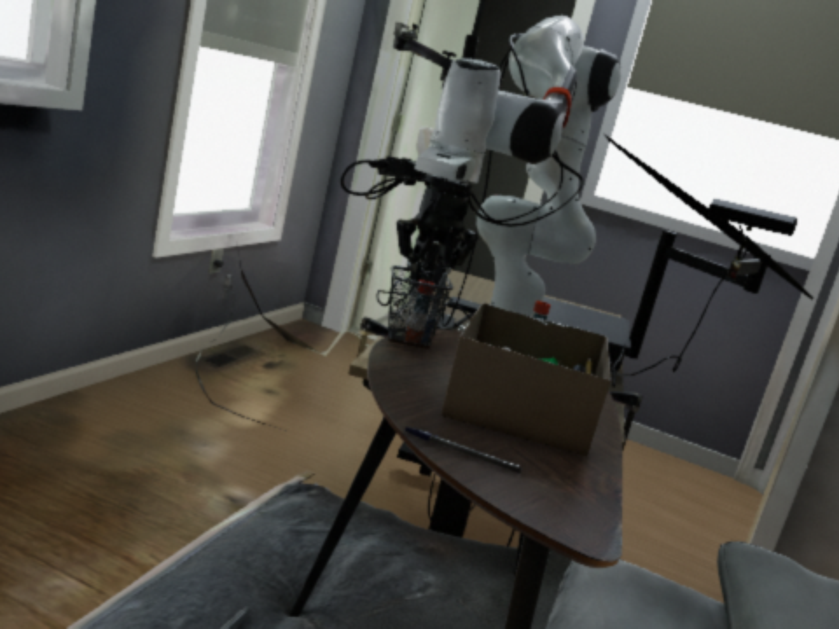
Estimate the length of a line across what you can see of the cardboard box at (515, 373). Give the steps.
Actual span ≈ 19.8 cm
Opposite edges: (454, 356), (604, 398)
Span in the image = √((604 - 454)² + (398 - 356)²) = 156 px
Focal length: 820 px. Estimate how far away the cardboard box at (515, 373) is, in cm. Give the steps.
Depth = focal length · actual span / span in the image = 820 · 19.8 / 156 = 104.1 cm
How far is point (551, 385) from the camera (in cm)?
104.4
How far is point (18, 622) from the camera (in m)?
1.835
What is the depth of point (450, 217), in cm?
129.4
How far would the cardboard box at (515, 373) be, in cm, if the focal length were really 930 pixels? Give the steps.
Depth = focal length · actual span / span in the image = 930 · 19.8 / 156 = 118.0 cm
